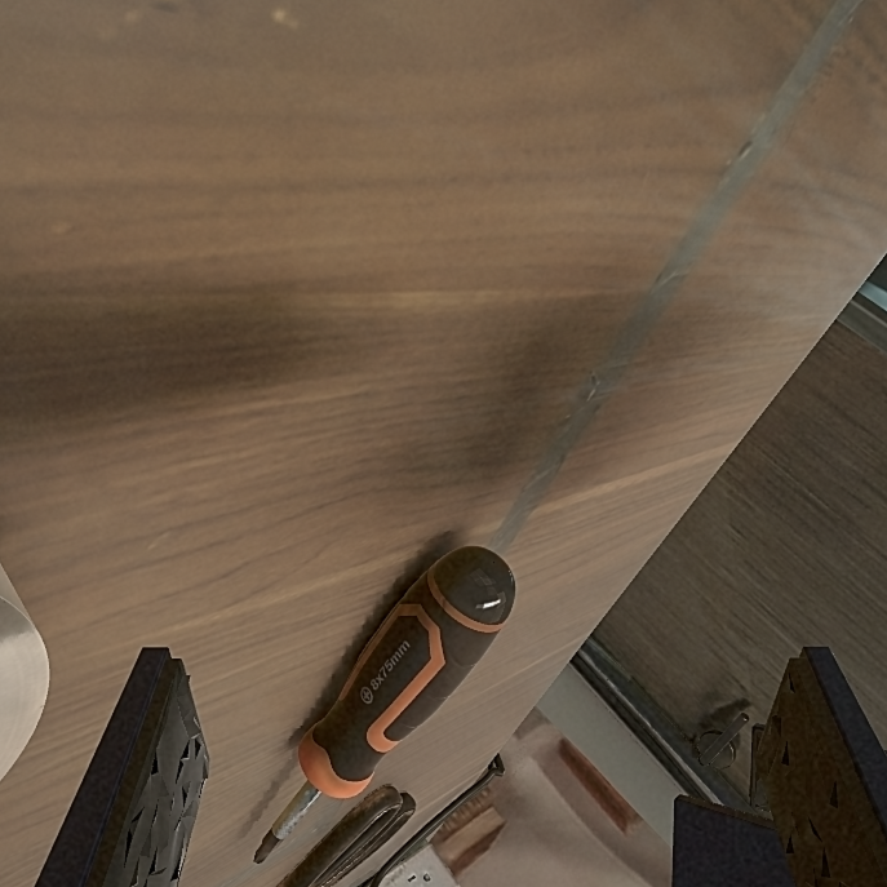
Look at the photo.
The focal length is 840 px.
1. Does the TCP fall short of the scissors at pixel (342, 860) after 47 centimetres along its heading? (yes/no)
no
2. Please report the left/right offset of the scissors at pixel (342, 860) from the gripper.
left 7.1 centimetres
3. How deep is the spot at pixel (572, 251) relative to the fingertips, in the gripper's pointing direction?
14.0 centimetres
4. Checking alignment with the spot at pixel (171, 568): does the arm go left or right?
left
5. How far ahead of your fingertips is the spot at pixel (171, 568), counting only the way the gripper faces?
7.2 centimetres
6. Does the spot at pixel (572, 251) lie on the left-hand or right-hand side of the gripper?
right
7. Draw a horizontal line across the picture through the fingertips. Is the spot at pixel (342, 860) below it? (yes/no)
yes
